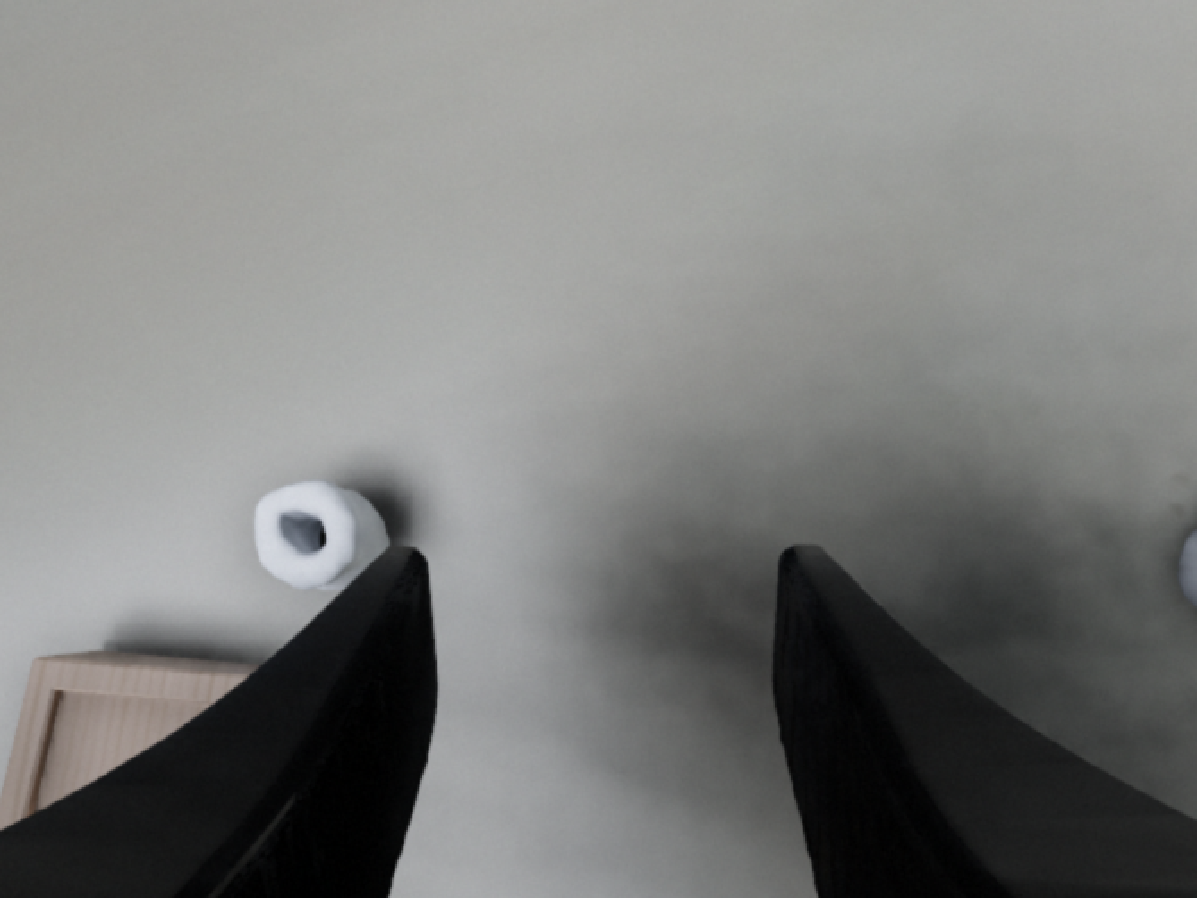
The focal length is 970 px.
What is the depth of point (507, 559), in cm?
18.7
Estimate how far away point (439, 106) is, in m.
0.213
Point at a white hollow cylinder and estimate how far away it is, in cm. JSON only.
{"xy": [322, 505], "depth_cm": 16.5}
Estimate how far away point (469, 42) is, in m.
0.218
